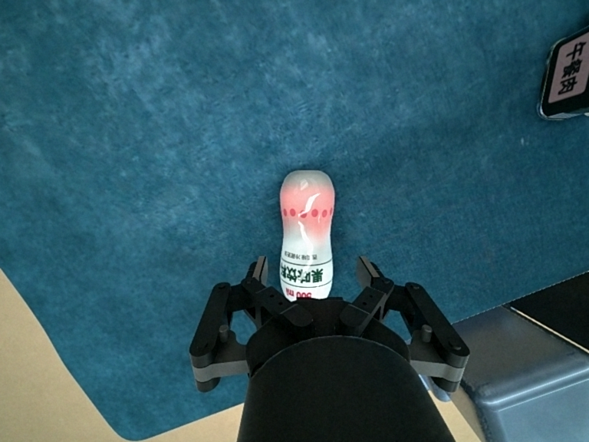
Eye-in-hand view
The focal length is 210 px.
sensor-to-pixel (129,409) distance: 36.2 cm
depth to pixel (539,181): 29.5 cm
dist pixel (444,44) to pixel (560,81): 14.4 cm
distance camera to pixel (245,4): 25.8 cm
